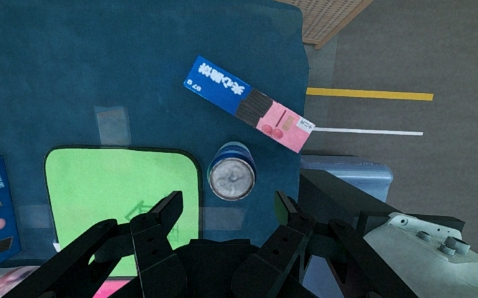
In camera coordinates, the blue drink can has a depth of seventeen centimetres.
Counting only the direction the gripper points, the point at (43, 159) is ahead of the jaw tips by thirteen centimetres.
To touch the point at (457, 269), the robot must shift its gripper thirty-three centimetres right, fourteen centimetres down and five centimetres forward.
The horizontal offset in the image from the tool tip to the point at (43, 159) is thirty-five centimetres left.
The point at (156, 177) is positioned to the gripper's left.
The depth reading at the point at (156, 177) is twenty-eight centimetres.
